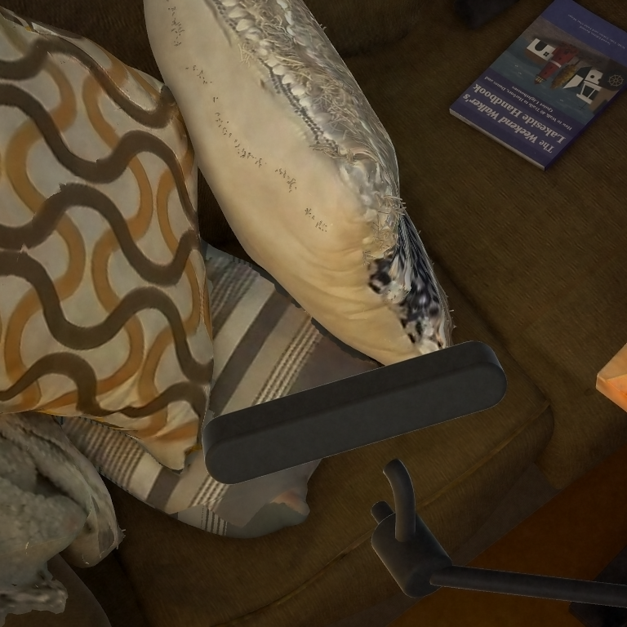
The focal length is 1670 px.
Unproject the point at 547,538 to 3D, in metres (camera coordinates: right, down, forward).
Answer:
(0.322, 0.310, 2.298)

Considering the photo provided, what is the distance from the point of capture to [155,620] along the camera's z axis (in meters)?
1.785

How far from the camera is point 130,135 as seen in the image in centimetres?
167.2

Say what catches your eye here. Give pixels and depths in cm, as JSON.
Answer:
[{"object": "purple book", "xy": [536, 67], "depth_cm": 210.6}, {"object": "cream tasselled pillow", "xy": [278, 78], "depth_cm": 163.5}]

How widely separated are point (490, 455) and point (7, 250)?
618 millimetres

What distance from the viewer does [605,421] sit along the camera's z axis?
74.15 inches

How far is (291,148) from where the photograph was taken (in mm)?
1596

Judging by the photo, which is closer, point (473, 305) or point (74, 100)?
point (74, 100)

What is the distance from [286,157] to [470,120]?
1.762ft

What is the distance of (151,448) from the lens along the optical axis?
1751 mm

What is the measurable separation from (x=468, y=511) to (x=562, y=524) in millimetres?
473

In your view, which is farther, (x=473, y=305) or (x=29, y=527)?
(x=473, y=305)

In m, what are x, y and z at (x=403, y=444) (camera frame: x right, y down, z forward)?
(0.101, 0.146, 1.861)

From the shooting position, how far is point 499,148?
6.764ft

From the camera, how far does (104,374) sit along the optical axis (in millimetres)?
1610

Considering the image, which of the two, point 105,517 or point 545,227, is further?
point 545,227

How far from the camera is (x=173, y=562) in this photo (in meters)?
1.824

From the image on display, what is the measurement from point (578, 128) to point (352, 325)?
46.1 centimetres
